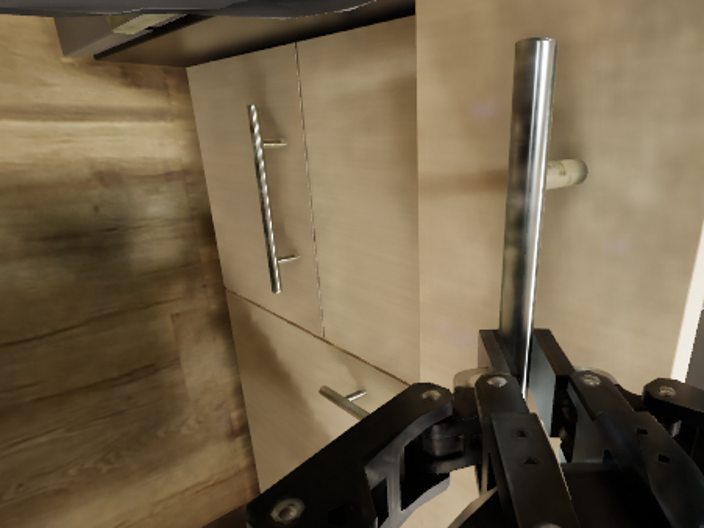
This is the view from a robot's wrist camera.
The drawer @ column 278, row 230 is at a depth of 24.0 inches.
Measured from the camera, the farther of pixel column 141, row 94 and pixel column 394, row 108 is pixel column 141, row 94.
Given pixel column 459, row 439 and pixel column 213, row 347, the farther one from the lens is pixel column 213, row 347.
